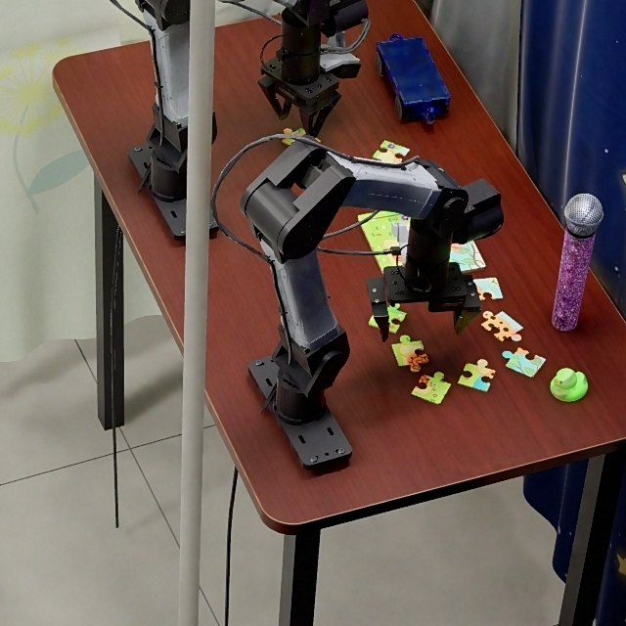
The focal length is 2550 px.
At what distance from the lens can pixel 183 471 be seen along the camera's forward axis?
290.9cm

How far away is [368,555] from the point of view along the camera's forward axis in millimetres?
4175

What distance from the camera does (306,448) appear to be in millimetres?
3292

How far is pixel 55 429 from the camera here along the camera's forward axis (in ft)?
14.233

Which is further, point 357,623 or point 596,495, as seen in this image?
point 357,623

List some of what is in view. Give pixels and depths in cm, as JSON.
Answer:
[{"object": "blue toy train wagon", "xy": [424, 93], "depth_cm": 378.2}, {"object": "green rubber toy", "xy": [573, 383], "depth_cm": 339.4}, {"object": "purple glitter toy microphone", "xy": [577, 255], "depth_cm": 339.7}]

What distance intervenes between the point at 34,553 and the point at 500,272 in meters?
1.016

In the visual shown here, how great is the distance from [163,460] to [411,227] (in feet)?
3.822

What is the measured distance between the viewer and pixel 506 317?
3.511 m

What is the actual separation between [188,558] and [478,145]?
1.012m

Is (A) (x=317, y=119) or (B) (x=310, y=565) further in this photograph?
(A) (x=317, y=119)

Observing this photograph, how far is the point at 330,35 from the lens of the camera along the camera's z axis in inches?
142.62

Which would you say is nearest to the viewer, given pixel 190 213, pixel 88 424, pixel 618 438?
pixel 190 213

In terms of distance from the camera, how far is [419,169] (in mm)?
3186

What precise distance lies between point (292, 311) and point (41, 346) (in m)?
1.376

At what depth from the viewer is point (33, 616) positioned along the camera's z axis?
13.291 feet

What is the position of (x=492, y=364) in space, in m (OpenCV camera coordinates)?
(0.243, 0.070, 3.449)

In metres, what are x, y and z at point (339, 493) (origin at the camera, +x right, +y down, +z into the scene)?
(0.035, 0.232, 3.271)
